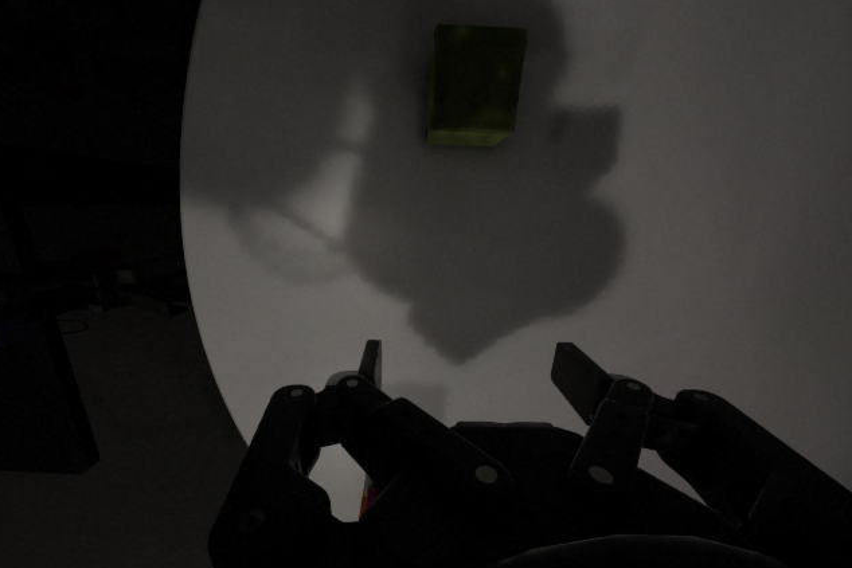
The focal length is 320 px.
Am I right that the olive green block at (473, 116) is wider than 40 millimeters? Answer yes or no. Yes
